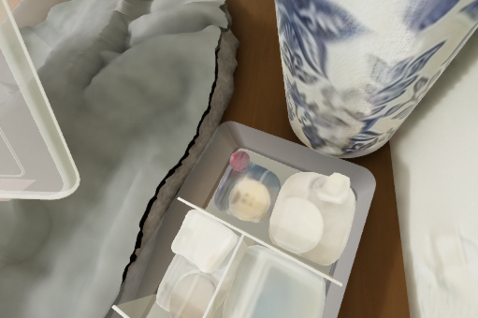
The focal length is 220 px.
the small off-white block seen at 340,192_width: 0.015m
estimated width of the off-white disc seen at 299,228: 0.028m
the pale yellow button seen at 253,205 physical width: 0.024m
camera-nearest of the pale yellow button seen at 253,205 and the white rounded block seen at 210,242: the white rounded block
